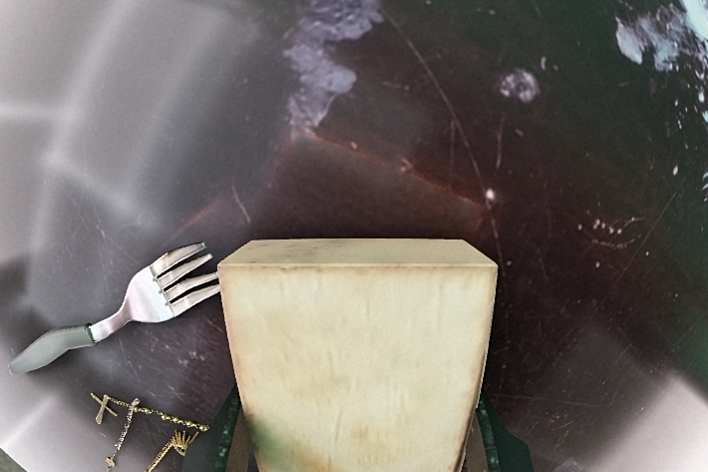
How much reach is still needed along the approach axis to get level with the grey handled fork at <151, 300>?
Estimated 0.015 m.
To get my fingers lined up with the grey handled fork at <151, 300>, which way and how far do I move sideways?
Approximately 0.082 m left.
